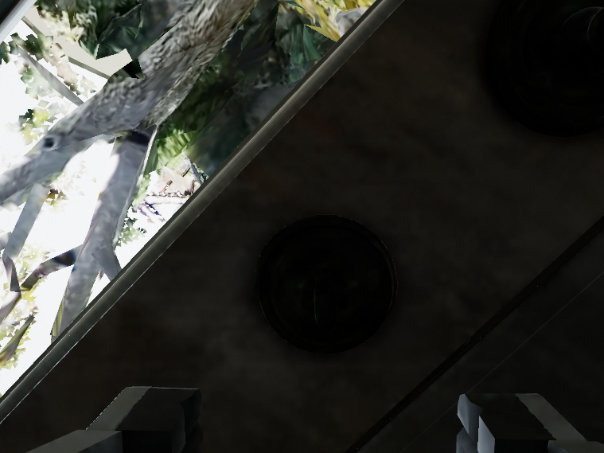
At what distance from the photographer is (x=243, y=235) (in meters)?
0.184

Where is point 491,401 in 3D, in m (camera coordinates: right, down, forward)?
(0.035, 0.033, 0.077)

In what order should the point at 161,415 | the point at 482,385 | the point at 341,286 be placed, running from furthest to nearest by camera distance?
the point at 482,385 → the point at 341,286 → the point at 161,415

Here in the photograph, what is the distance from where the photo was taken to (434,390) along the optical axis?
18.9 cm

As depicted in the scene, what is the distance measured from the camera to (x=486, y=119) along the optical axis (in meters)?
0.175

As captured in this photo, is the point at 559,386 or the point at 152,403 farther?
the point at 559,386

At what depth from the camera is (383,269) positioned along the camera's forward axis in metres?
0.176

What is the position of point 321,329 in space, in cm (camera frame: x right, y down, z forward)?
(0.8, 4.0, 15.8)

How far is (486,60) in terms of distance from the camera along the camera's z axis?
0.171m

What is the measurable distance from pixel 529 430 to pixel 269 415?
0.146 metres

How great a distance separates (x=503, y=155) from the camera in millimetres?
176

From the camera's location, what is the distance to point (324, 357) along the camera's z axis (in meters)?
0.188

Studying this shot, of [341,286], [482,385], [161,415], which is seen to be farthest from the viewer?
[482,385]

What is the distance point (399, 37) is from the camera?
17.3 centimetres

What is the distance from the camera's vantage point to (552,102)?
16.5cm

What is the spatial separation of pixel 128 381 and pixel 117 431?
0.141m

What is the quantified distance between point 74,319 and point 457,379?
0.181 meters

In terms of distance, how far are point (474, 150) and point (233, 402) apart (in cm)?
15.6

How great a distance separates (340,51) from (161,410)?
15.5 cm

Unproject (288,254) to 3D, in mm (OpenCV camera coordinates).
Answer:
(-6, 12, 173)

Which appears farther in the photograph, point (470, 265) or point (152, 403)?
point (470, 265)

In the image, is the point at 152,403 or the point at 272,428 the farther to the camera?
the point at 272,428

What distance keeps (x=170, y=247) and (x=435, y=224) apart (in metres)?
0.118
